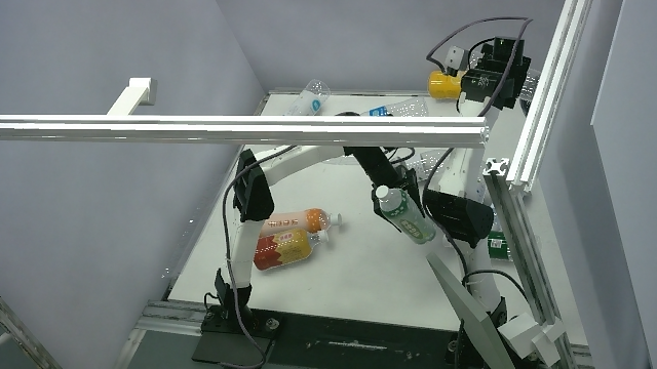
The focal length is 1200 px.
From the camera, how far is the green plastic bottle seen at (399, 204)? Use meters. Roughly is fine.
2.5 metres
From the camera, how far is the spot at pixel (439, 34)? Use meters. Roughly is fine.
3.0 metres
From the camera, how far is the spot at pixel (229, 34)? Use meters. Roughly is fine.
3.2 metres
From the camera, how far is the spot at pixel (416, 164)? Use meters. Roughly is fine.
2.9 metres
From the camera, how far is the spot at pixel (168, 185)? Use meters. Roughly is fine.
3.0 metres
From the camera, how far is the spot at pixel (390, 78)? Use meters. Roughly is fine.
3.2 metres
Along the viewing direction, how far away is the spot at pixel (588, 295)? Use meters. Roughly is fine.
1.9 metres
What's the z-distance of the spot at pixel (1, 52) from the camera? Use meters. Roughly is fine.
2.5 metres
